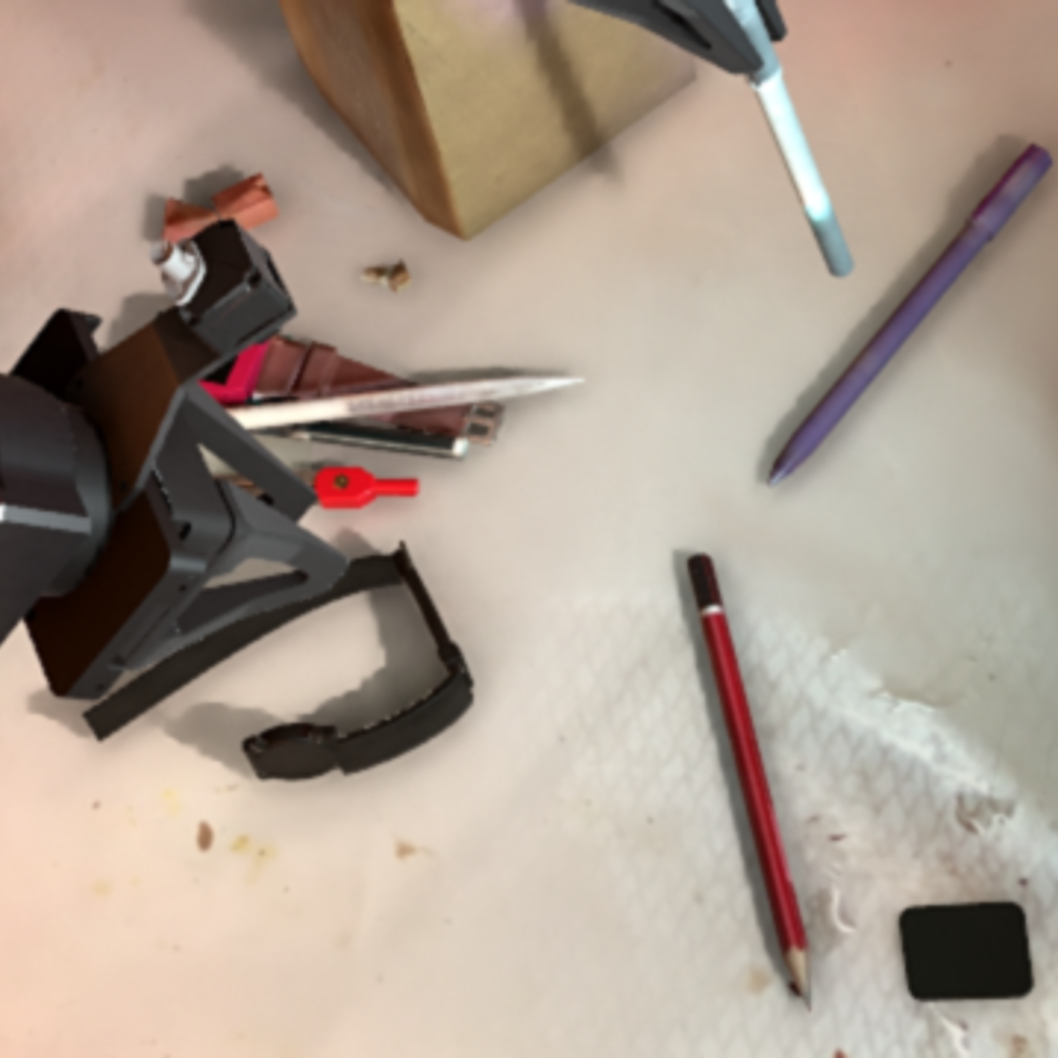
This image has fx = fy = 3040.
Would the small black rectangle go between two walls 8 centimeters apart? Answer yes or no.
yes
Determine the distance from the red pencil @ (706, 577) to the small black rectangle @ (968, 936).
around 15.2 centimeters
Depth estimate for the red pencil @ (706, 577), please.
around 102.5 centimeters
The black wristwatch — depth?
around 101.6 centimeters
